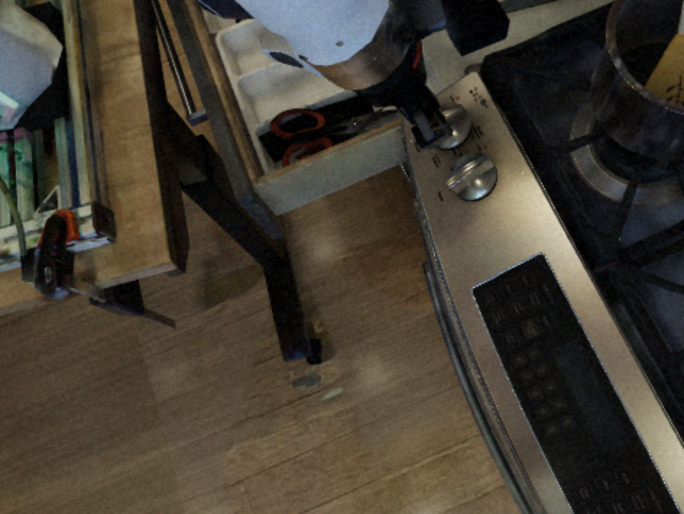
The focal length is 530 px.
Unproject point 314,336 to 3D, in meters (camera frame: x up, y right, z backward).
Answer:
(-0.227, -0.076, -1.516)

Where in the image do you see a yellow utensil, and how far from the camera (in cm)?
(677,71), 49.7 cm

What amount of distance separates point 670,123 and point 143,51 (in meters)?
0.676

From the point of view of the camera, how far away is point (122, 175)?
706 mm

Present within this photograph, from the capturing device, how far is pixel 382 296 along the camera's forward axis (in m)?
1.517

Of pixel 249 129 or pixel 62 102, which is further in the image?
pixel 249 129

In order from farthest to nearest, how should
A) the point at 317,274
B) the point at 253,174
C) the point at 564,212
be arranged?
the point at 317,274 > the point at 253,174 > the point at 564,212

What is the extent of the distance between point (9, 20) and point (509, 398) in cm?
69.8

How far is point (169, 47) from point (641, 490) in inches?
33.18

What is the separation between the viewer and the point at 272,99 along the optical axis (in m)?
0.875

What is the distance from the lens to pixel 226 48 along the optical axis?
884 mm

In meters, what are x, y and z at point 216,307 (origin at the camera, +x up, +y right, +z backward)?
(-0.150, -0.366, -1.595)

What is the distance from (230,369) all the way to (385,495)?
550mm

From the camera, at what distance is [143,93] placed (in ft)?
2.434

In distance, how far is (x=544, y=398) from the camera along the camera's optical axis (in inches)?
20.42

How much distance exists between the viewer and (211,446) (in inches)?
57.98

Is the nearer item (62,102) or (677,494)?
(677,494)

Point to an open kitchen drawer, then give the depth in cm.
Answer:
(234, 138), 76.1 cm

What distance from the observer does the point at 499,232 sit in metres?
0.567
